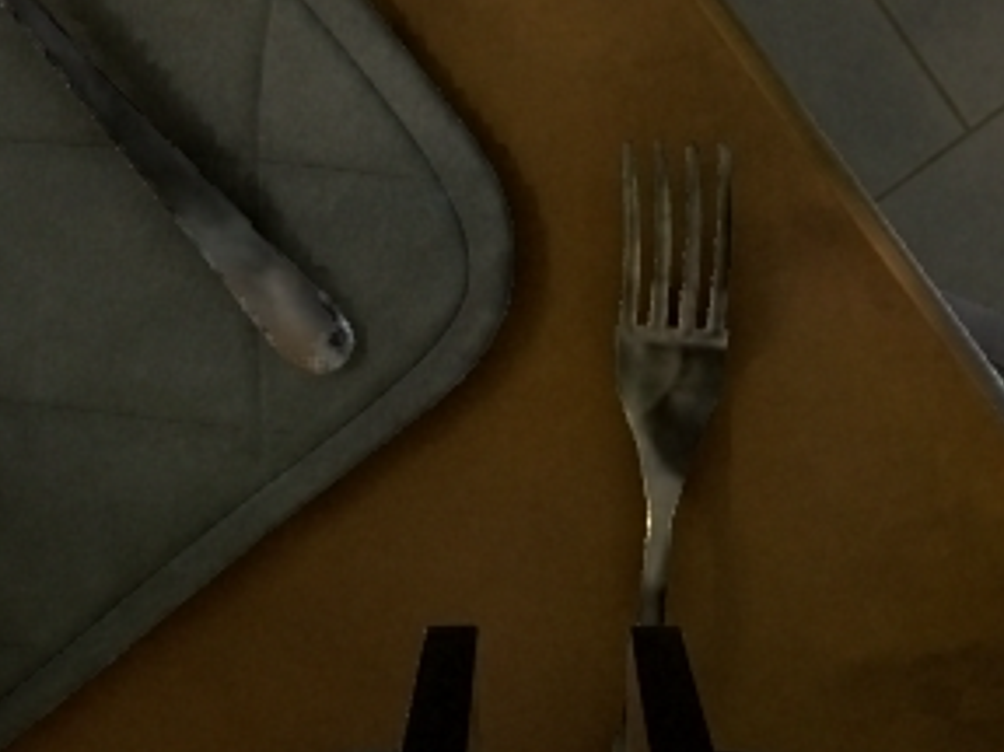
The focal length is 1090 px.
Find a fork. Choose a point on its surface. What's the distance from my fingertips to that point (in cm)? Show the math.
Where the fingertips would meet: at (555, 699), depth ~ 15.3 cm
Fork: at (683, 389), depth ~ 21.6 cm
Forward = object depth - fingertip depth = 21.6 - 15.3 = 6.3 cm
Right of the fingertips ~ 2.6 cm
Down from the fingertips ~ -3.8 cm
Distance = sqrt(forward**2 + right**2 + down**2) = sqrt(6.3**2 + 2.6**2 + (-3.8)**2) = 7.8 cm
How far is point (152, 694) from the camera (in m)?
0.229
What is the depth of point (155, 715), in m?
0.230
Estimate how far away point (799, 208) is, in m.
0.213
